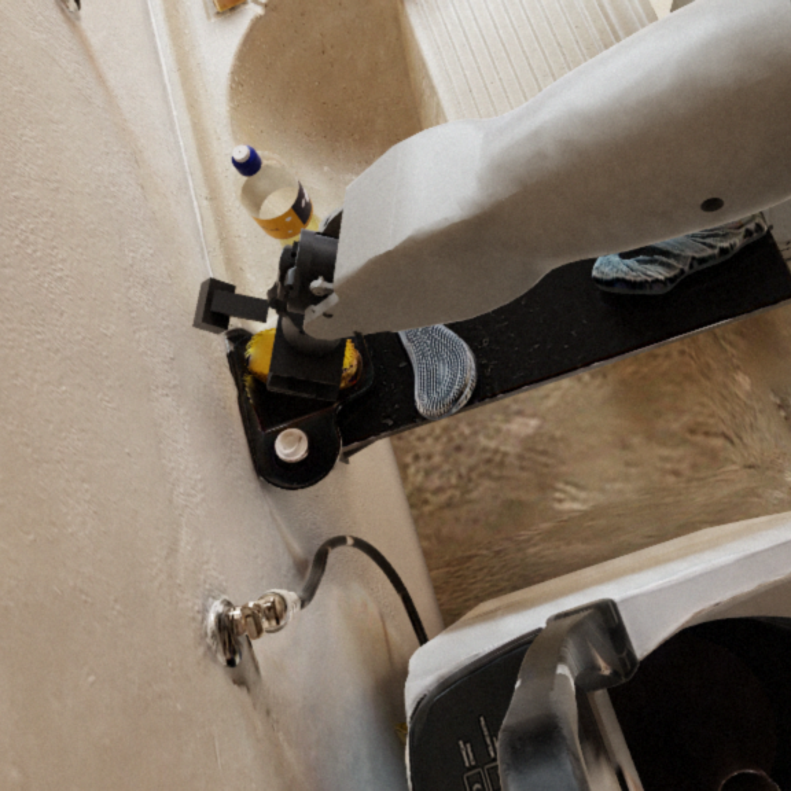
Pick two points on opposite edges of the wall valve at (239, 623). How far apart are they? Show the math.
Actual size: about 6.5 cm
Edge pixels: (213, 645), (280, 590)
Apparent size = sqrt((280 - 213)^2 + (645 - 590)^2) = 87 px
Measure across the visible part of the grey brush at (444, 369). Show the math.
Actual size: about 6.7 cm
Edge pixels: (414, 376), (476, 362)
Apparent size = sqrt((476 - 414)^2 + (376 - 362)^2) = 64 px
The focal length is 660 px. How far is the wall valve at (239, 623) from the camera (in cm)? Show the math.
Distance = focal length * actual size / apparent size = 660 * 6.5 / 87 = 49.3 cm
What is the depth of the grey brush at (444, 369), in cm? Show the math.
Distance = focal length * actual size / apparent size = 660 * 6.7 / 64 = 69.1 cm
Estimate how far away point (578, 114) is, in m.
0.321
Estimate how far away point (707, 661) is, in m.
1.112
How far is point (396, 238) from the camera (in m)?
0.385
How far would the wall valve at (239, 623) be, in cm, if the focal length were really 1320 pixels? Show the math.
Distance = focal length * actual size / apparent size = 1320 * 6.5 / 87 = 98.6 cm
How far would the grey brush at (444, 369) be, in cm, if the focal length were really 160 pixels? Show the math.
Distance = focal length * actual size / apparent size = 160 * 6.7 / 64 = 16.8 cm
